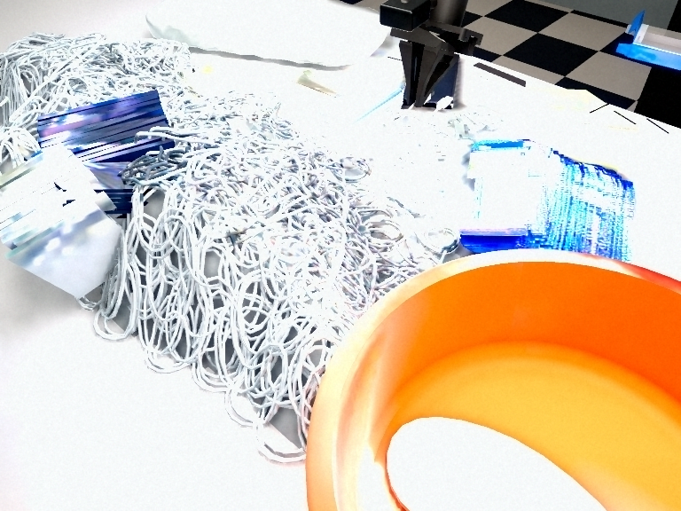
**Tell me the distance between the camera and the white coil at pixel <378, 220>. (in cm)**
Approximately 63.0 cm.

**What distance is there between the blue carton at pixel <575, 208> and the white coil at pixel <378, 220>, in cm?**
Approximately 22.2 cm.

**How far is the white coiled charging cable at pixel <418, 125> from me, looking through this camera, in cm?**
Approximately 66.2 cm.

